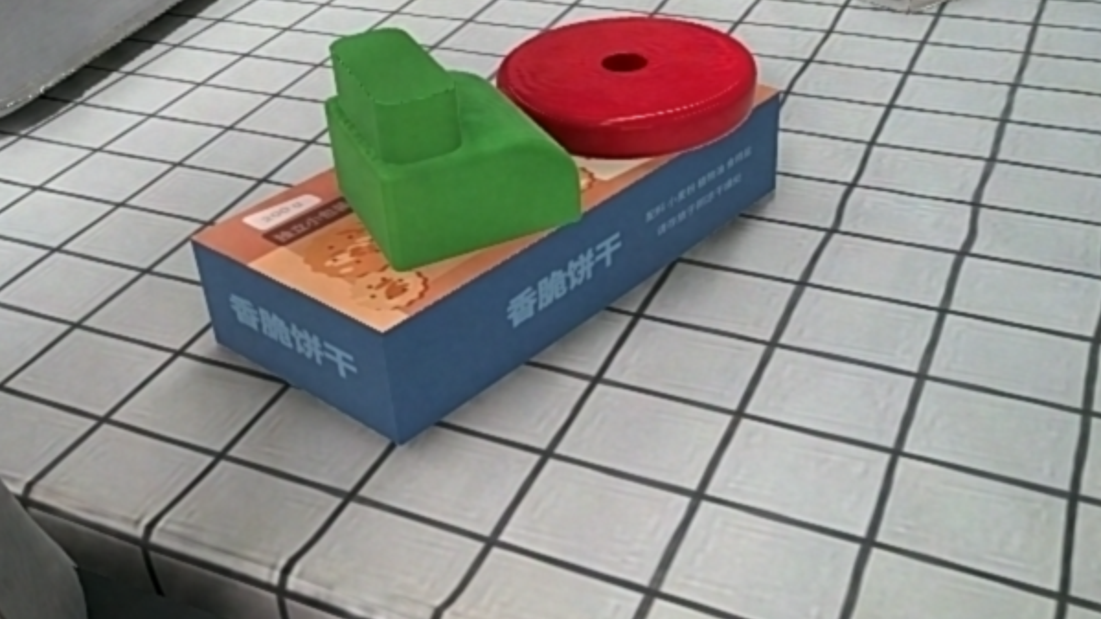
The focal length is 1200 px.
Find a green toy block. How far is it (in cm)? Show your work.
Position in the image: (410, 186)
Endpoints: (418, 44), (479, 249)
Apparent size = √((479 - 418)² + (249 - 44)²) = 214 px
Physical size ≈ 6.7 cm
Depth = focal length × physical size / apparent size = 1200 × 6.7 / 214 = 37.6 cm
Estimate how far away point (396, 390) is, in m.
0.359
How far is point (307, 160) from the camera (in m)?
0.539
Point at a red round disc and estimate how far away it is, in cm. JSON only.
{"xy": [636, 74], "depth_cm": 44.2}
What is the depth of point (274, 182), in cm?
52.4
